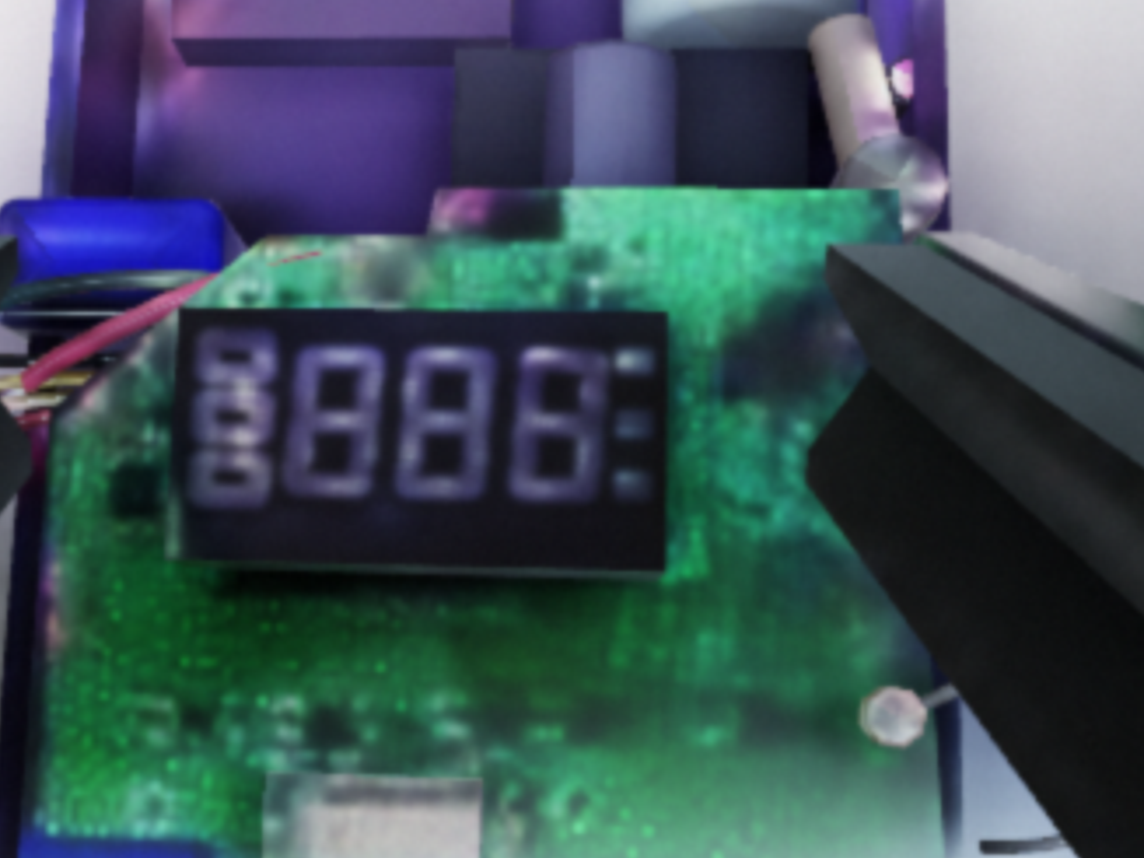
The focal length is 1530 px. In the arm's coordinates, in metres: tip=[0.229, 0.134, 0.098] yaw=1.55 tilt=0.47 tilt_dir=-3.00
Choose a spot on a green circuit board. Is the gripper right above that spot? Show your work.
Green circuit board: at (530, 618)
Going straight down, the gripper lands at: (426, 360)
Error right in the image ≈ 0.008 m
Error up in the image ≈ -0.022 m
Image right, in the arm's axes = (cos(yaw), sin(yaw)) = (cos(1.55), sin(1.55)) = (0.021, 1.000)
Image up, in the arm's axes = (-sin(yaw), cos(yaw)) = (-1.000, 0.021)
Move = error right × image right + error up × image up = 0.008 × (0.021, 1.000) + (-0.022) × (-1.000, 0.021) = (0.022, 0.008) m
Target = tip + move = (0.229, 0.134) + (0.022, 0.008) = (0.251, 0.142) m
Length of the move = √(0.022² + 0.008²) = 0.023 m
Lined up (within 0.02 m)? 0.023 ≥ 0.02, so no
